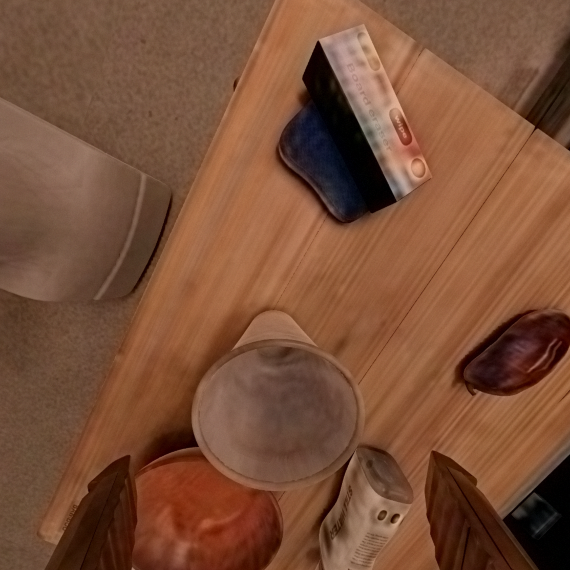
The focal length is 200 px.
How far away does the white printed water bottle seen at [373, 509] sit from the point where this was shot? ~23.4 cm
I want to know how far the whitish cup seen at [270, 433] is from the camera. ~15.8 cm
Please report the distance between the lens and the point at [201, 360]. ~24.4 cm
What's the camera's distance to the dark vegetable seen at [527, 343]? ~24.1 cm
What depth does the camera see the point at [474, 370] at? ~25.7 cm
Which has the larger depth value, the point at [343, 17] or the point at [220, 565]? the point at [220, 565]
Say which is nearer to the lens: the point at [120, 114] or the point at [375, 247]. the point at [375, 247]
